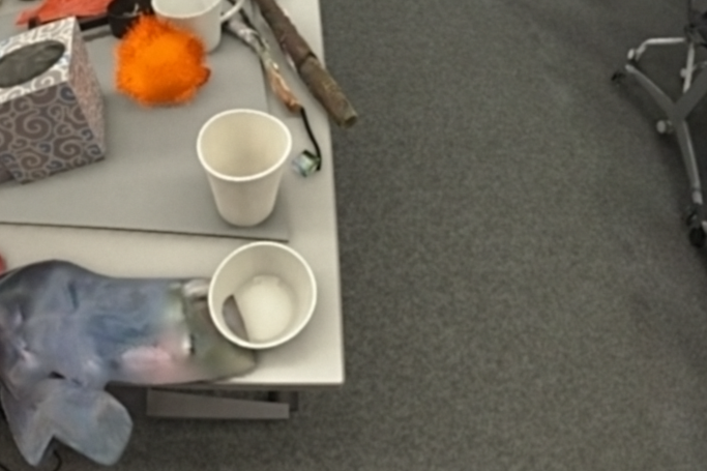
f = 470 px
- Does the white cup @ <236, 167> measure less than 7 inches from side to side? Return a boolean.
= True
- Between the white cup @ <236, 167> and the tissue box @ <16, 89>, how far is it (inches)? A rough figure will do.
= 9
